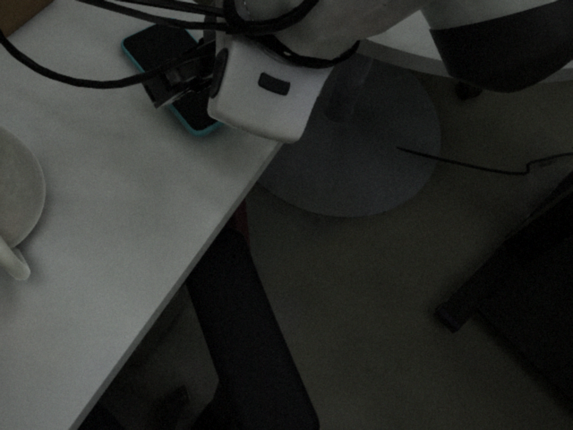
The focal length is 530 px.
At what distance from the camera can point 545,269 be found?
4.058ft

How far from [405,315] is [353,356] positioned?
0.539 feet

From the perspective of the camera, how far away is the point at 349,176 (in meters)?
1.376

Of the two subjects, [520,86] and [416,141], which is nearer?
[520,86]

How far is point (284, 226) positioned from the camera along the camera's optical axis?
1313 mm

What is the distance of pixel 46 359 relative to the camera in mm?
417

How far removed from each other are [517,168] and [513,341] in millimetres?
549

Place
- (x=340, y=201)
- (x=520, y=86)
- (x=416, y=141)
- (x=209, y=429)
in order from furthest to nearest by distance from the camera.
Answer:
1. (x=416, y=141)
2. (x=340, y=201)
3. (x=209, y=429)
4. (x=520, y=86)

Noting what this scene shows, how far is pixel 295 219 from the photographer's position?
132.5 centimetres

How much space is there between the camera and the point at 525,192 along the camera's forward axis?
145.7cm

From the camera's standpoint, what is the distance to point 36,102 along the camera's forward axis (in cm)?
51.4

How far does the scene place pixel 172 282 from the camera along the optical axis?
1.499 ft

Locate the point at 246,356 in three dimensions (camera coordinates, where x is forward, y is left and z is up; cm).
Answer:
(49.2, 3.7, -13.1)

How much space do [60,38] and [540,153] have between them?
136.6 centimetres

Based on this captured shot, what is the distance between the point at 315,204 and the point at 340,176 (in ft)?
0.347

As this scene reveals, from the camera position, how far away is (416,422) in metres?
1.155

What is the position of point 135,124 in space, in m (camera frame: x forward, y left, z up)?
(0.519, 0.147, 0.089)

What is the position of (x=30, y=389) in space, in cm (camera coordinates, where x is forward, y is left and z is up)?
(40.6, 19.5, -13.3)

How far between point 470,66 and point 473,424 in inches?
41.45

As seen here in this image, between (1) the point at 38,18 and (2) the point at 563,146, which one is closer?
(1) the point at 38,18

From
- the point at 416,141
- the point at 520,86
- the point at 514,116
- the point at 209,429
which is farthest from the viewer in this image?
the point at 514,116

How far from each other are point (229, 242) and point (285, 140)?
8.17 inches
